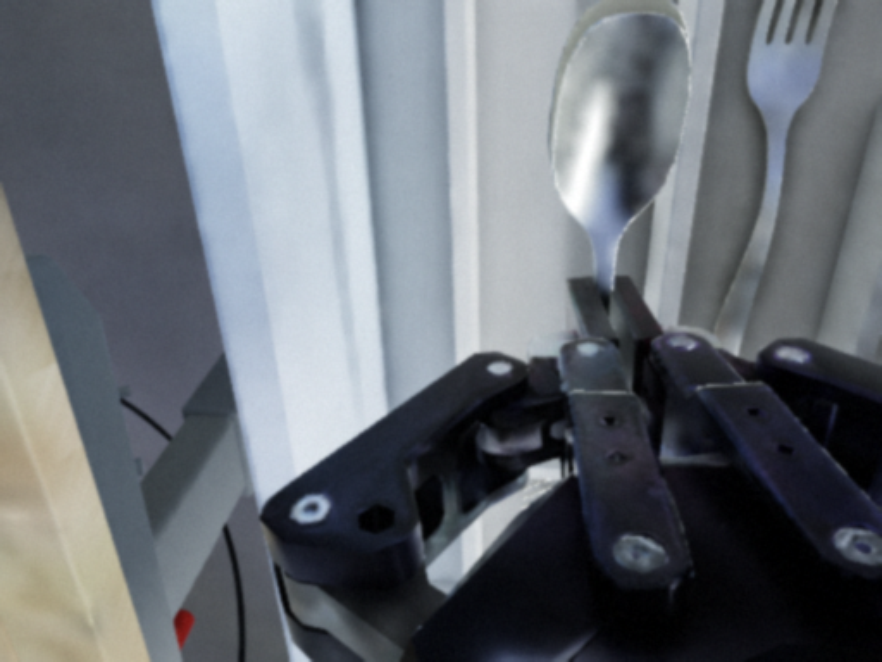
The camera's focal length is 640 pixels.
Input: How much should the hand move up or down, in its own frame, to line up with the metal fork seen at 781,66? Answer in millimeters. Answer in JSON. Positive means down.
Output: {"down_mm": -53}
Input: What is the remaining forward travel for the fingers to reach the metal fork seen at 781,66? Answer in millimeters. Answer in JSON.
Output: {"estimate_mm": 94}
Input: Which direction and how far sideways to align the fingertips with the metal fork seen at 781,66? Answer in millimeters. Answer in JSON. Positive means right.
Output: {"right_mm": 76}
